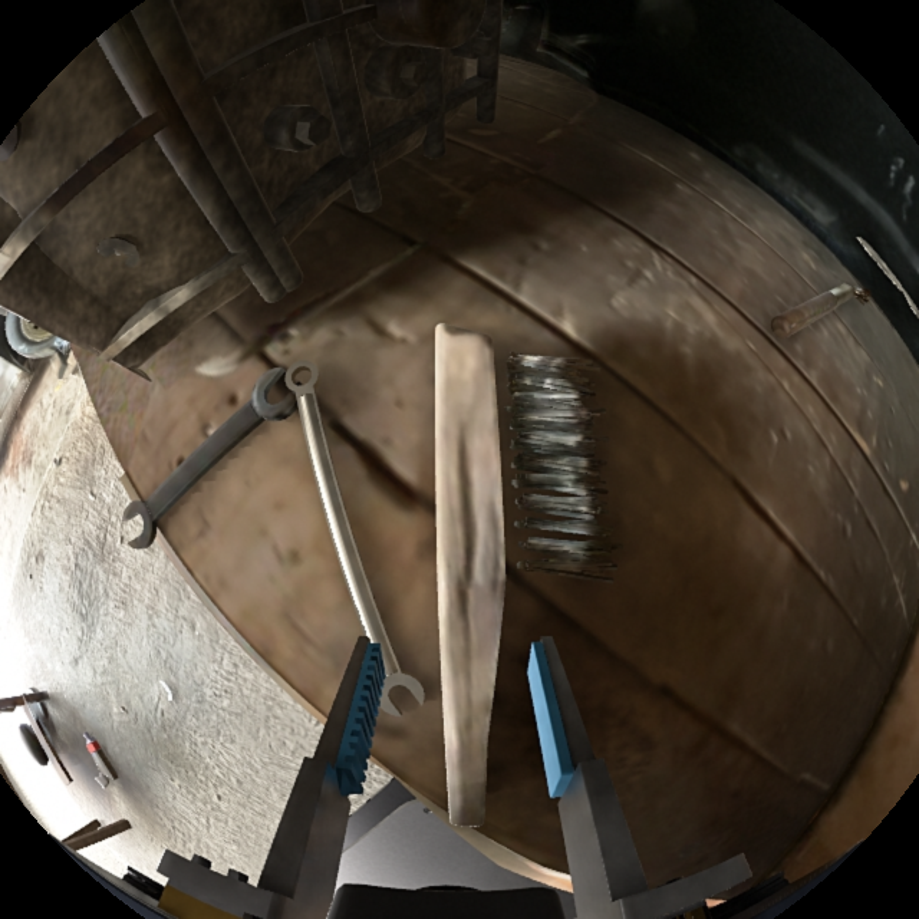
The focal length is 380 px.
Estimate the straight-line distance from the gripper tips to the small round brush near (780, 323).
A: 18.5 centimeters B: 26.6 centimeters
B
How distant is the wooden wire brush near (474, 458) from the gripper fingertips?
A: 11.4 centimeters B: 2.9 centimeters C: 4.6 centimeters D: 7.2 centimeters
D
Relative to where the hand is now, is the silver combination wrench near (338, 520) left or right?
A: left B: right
A
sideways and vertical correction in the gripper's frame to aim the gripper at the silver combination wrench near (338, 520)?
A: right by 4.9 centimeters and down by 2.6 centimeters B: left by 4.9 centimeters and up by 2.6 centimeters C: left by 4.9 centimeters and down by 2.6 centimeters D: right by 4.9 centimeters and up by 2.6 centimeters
B
